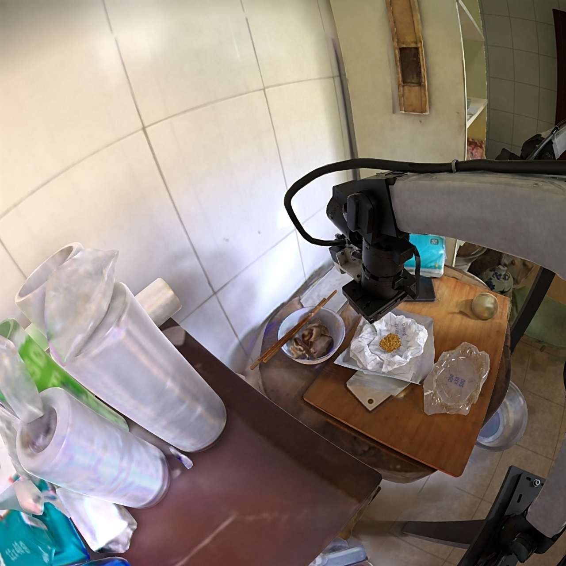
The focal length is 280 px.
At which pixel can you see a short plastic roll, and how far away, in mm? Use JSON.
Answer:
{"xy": [49, 430], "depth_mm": 145}

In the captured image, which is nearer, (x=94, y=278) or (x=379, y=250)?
(x=94, y=278)

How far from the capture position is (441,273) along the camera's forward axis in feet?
1.937

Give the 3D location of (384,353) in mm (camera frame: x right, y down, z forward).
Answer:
(182, 125, 462)

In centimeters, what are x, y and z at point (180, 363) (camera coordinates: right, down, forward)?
(-7.6, 5.9, 18.9)

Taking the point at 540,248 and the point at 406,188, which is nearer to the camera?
the point at 540,248

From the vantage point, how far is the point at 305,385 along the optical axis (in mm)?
505

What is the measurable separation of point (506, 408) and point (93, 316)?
138.7 centimetres

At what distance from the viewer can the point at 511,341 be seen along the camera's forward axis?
0.839m

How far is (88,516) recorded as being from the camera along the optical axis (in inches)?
5.48

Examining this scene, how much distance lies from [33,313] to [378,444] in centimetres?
48.7

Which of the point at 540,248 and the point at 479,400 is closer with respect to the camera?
the point at 540,248

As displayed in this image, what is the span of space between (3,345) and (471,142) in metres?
1.555

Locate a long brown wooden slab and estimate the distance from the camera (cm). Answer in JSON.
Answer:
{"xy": [414, 99], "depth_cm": 48.0}

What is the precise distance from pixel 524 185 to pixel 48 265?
36.7 centimetres

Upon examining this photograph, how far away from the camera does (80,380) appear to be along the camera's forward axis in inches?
5.12

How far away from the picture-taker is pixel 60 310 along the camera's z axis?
11.8cm

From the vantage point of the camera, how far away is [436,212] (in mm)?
192

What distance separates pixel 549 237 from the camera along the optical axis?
4.02 inches
